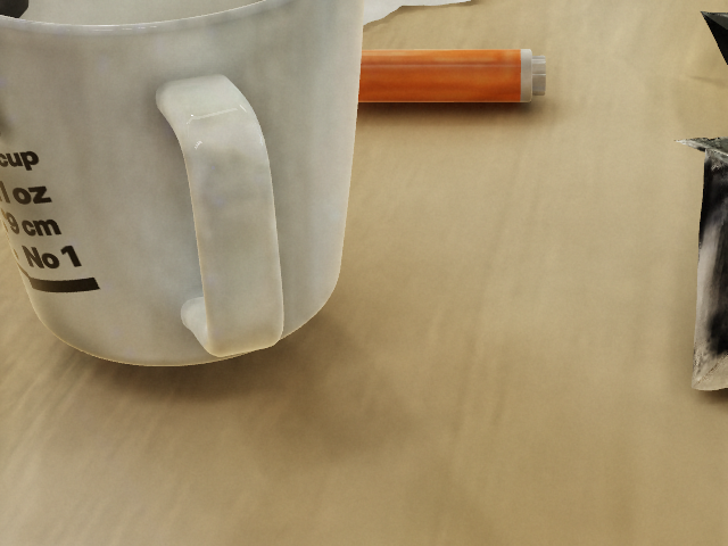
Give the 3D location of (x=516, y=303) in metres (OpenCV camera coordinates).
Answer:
(0.038, 0.008, 0.435)

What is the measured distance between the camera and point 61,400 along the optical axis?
0.407m

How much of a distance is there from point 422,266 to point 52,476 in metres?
0.117

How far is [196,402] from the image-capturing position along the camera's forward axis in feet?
1.328

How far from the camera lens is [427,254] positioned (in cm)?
45.6

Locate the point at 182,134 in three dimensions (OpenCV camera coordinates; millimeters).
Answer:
(-33, -25, 319)

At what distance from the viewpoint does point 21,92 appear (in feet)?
1.147

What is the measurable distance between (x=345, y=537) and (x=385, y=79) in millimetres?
193

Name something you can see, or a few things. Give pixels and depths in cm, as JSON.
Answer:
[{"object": "orange marker", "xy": [435, 73], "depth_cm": 51.9}]

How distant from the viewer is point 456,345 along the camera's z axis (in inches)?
16.57

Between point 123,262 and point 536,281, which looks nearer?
point 123,262

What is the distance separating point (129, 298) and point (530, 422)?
94 mm

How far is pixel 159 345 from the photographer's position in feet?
1.264

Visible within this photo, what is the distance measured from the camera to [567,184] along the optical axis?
0.485 m

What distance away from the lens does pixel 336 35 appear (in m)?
0.362

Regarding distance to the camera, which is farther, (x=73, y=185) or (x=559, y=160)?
(x=559, y=160)

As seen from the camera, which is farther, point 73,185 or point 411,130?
point 411,130

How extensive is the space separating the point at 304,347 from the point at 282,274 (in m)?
0.042
